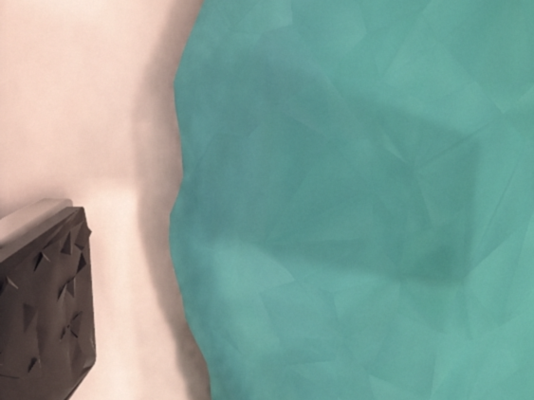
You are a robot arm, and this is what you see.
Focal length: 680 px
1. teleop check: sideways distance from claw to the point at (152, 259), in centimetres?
left: 3
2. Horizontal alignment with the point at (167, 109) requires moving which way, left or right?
left
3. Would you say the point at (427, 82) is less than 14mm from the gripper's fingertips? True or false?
False.
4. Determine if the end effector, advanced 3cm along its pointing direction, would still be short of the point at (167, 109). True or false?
False.
